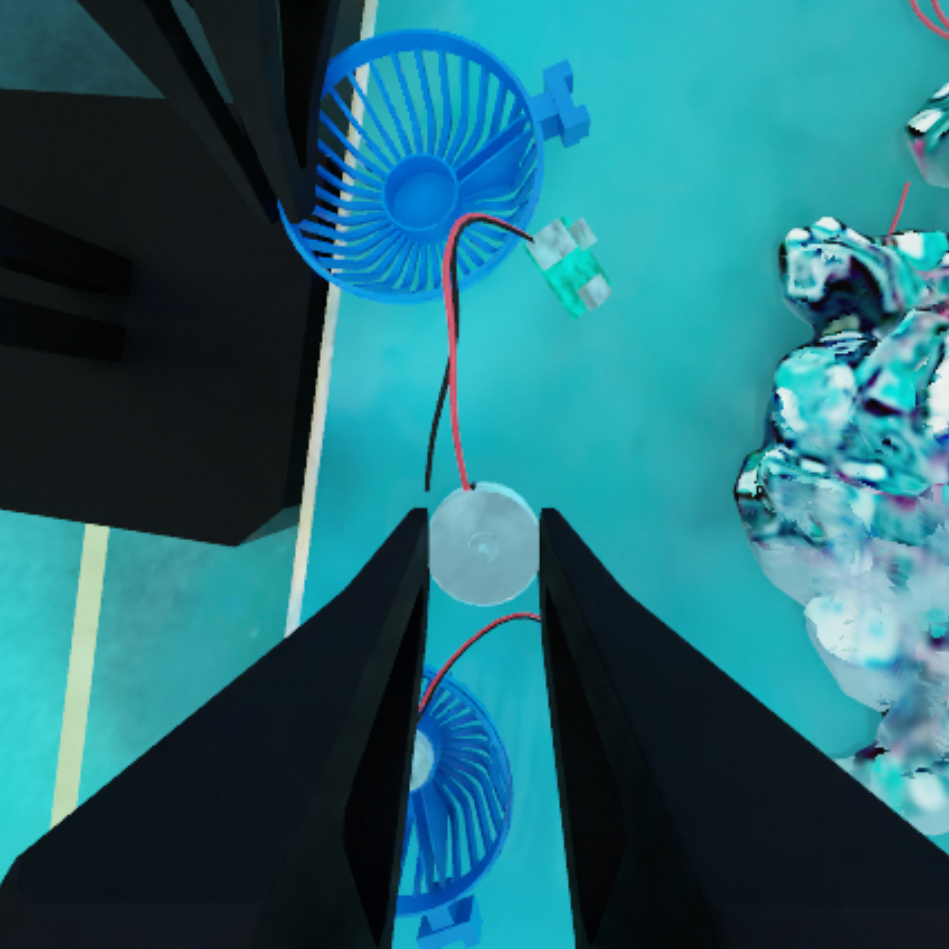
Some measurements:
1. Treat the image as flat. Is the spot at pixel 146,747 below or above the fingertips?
below
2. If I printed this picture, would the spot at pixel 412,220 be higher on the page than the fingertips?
yes
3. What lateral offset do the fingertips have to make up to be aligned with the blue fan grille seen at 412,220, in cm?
2.6 cm left
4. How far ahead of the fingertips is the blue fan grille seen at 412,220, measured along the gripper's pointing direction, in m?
0.131 m
